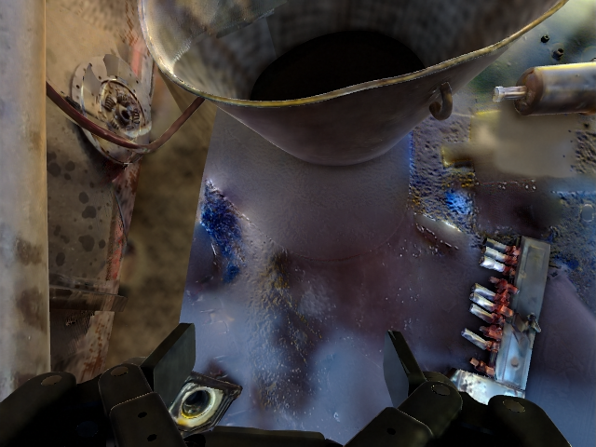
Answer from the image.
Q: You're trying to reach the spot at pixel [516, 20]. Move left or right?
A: right
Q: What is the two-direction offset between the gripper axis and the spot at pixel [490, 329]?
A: right by 25.5 cm and down by 13.6 cm
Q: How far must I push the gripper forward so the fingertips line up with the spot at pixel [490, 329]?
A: 29.6 cm
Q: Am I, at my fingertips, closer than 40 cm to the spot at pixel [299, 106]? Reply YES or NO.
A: YES
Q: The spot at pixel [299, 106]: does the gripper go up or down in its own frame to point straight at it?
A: up
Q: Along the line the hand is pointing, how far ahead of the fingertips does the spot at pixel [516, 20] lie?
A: 27.2 cm
